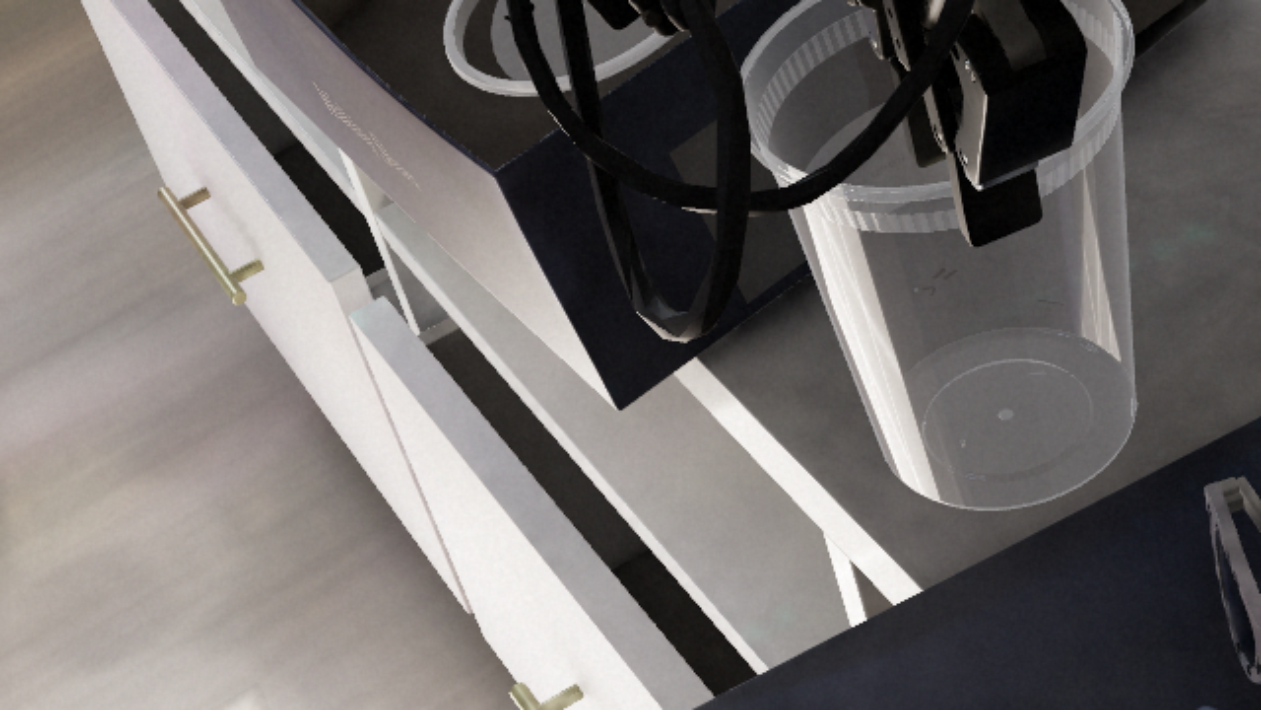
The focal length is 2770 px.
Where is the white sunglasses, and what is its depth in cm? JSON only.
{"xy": [1230, 499], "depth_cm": 75.5}
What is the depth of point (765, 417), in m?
0.929
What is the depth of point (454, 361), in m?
1.459
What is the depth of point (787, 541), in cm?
116.8
